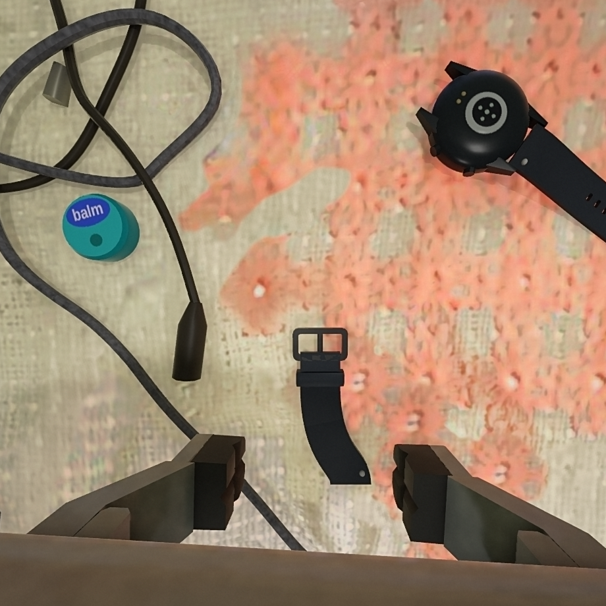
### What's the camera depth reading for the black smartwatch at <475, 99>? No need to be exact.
about 12 cm

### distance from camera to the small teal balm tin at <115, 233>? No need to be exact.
about 13 cm

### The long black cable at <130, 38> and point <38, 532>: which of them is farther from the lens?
the long black cable at <130, 38>

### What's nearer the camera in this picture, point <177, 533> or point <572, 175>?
point <177, 533>

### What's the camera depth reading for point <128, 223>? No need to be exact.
about 13 cm

